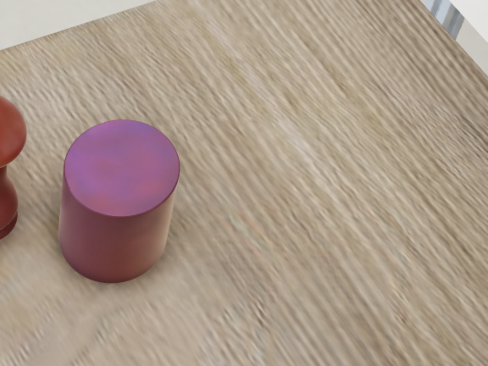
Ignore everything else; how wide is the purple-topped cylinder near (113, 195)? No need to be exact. 4 centimeters
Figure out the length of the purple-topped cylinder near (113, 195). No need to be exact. 6 centimeters
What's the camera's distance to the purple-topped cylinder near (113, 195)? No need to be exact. 41 centimeters
